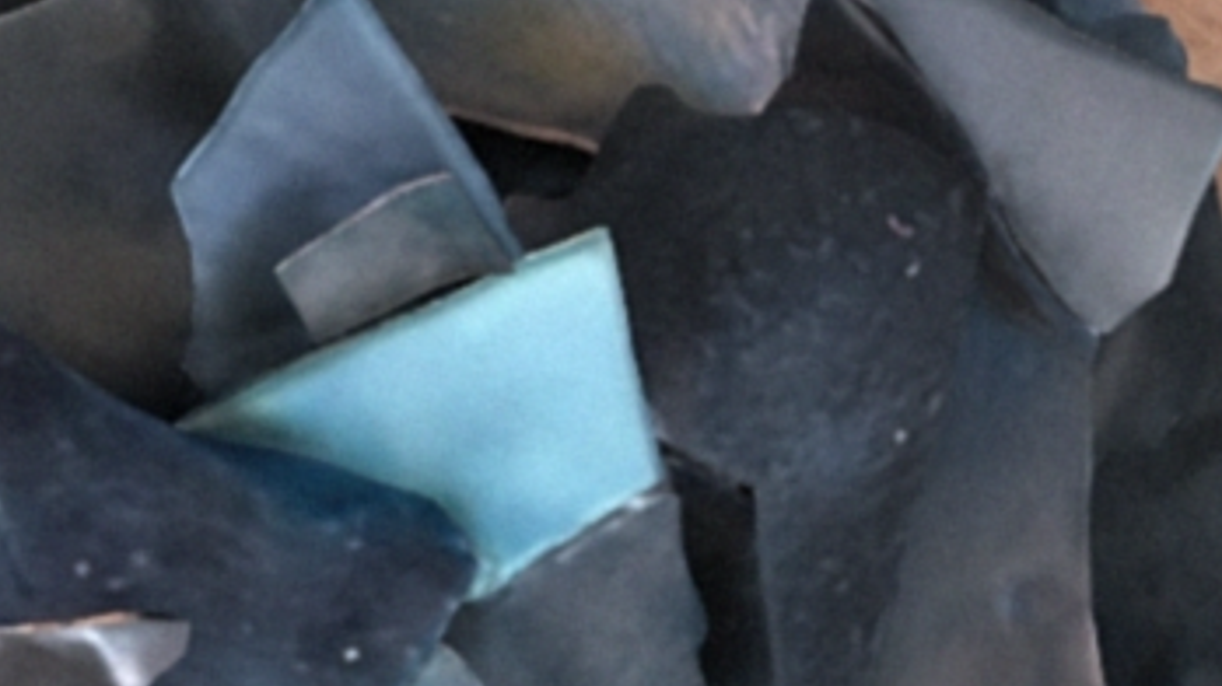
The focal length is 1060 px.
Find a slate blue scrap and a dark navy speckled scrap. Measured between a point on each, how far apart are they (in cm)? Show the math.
Slate blue scrap: at (264, 208), depth ≈ 8.8 cm
Dark navy speckled scrap: at (299, 565), depth ≈ 8.7 cm
Gap in the image plane ≈ 3.1 cm
Depth gap = 8.8 - 8.7 = 0.1 cm
Total distance = √(gap in the image plane² + depth gap²) = √(3.1² + 0.1²) = 3.1 cm
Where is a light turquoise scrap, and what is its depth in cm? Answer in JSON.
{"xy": [558, 400], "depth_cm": 9.5}
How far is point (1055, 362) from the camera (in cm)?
12.3
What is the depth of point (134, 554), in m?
0.086
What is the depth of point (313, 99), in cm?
8.8
